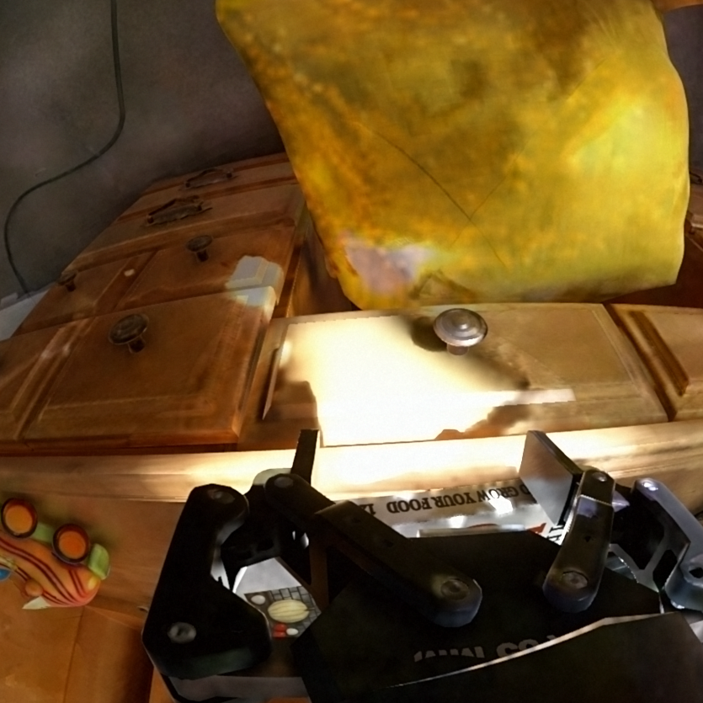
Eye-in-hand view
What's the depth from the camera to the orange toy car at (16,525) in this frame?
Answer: Its depth is about 18.7 cm.
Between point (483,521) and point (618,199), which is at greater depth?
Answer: point (618,199)
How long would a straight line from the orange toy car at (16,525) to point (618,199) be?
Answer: Around 50.9 cm.
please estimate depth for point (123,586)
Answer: About 33.8 cm from the camera.
